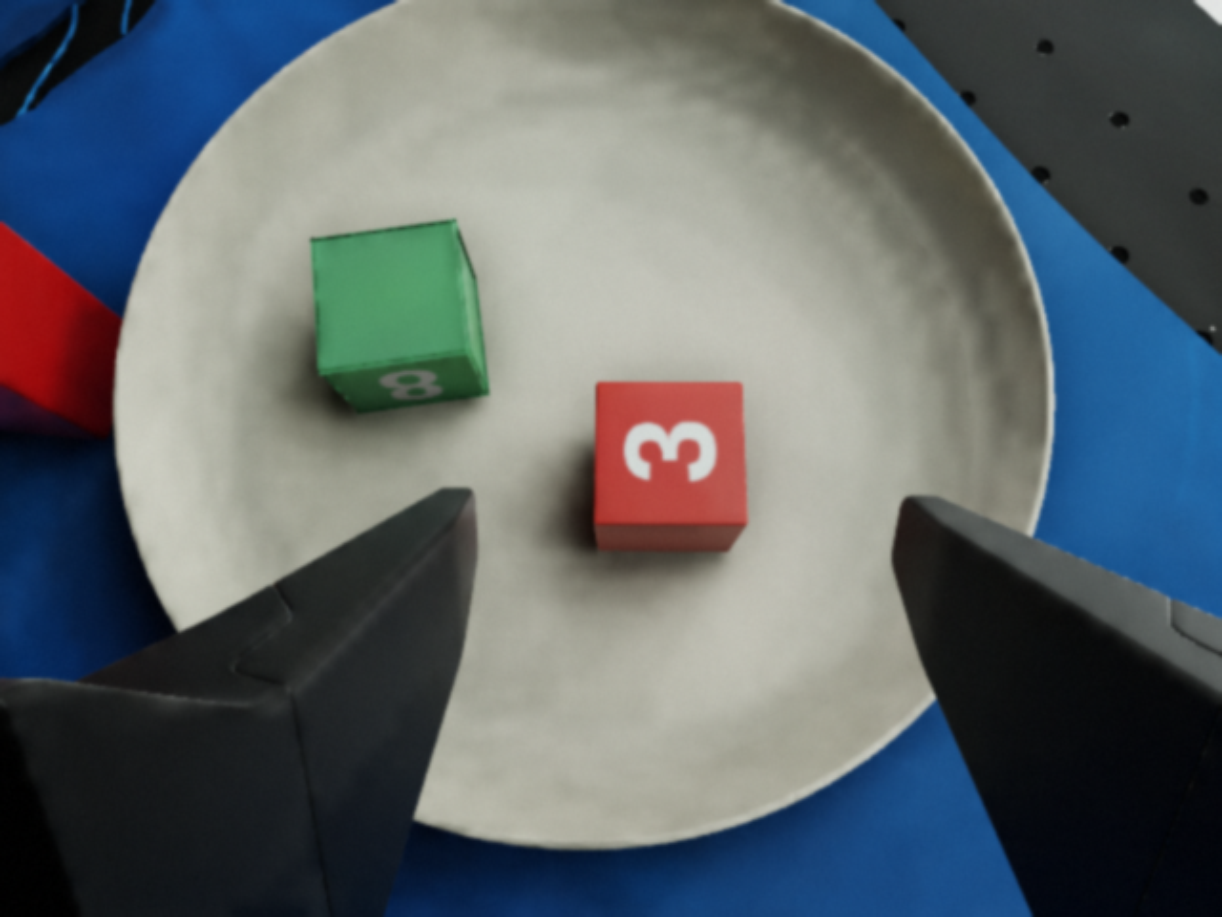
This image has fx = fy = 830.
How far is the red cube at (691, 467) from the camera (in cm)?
16.4
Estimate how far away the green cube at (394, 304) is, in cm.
19.0
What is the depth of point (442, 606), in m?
0.090
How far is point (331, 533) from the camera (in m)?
0.189
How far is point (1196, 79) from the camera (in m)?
0.229
